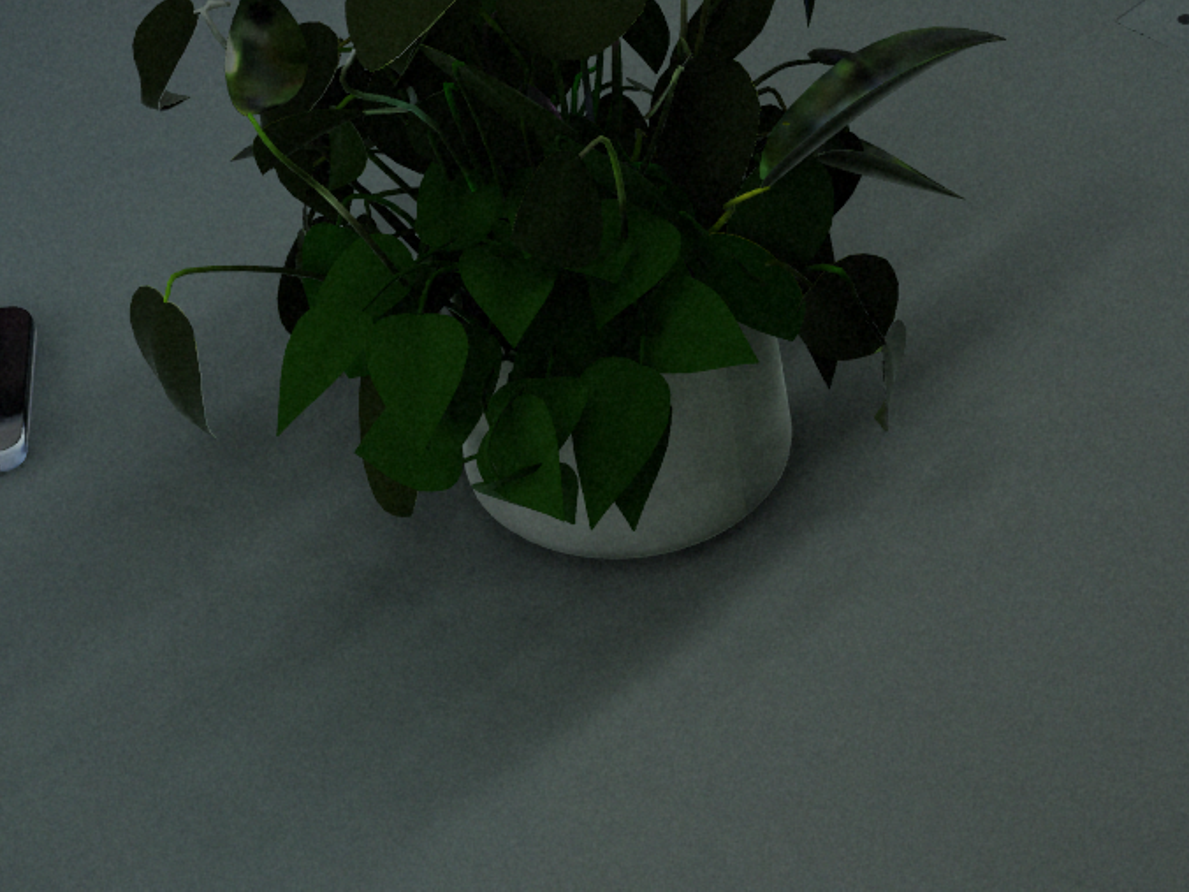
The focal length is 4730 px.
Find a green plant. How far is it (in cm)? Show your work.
Pixel: (530, 212)
Endpoints: (141, 88), (896, 280)
Apparent span = √((896 - 141)² + (280 - 88)²) = 779 px
Actual span ≈ 39.3 cm
Depth = focal length · actual span / apparent span = 4730 · 39.3 / 779 = 238.6 cm
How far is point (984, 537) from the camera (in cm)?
242.8
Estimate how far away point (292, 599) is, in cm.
244.7
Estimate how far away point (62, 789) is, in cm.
235.7
